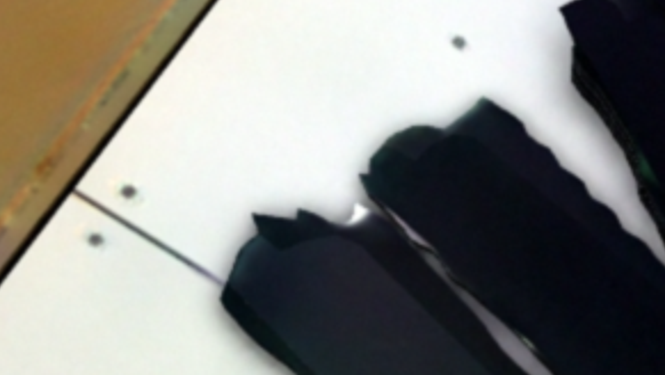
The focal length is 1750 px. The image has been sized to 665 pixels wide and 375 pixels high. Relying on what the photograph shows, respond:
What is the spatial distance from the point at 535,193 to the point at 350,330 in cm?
15.4

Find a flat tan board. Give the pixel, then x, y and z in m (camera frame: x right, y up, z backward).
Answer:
(1, 44), at (-0.236, 0.102, -1.275)

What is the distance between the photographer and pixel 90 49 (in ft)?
4.155

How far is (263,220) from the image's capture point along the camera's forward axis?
3.852ft

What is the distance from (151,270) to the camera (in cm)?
118.2

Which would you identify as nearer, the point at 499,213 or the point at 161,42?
the point at 499,213

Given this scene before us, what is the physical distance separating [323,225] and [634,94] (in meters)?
0.224

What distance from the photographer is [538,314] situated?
3.713ft

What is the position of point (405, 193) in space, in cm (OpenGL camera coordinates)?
(4.9, -0.4, -117.4)

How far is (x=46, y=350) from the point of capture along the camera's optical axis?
1.169 metres

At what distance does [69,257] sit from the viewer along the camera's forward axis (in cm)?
119.2

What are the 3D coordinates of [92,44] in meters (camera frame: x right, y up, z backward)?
(-0.171, 0.102, -1.268)

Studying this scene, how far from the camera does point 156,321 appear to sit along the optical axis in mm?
1168

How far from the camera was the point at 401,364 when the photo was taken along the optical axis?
1125mm

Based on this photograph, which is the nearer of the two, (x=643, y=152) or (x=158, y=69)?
(x=643, y=152)

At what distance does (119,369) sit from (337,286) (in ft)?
0.497

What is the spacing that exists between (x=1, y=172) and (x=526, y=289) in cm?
37.7
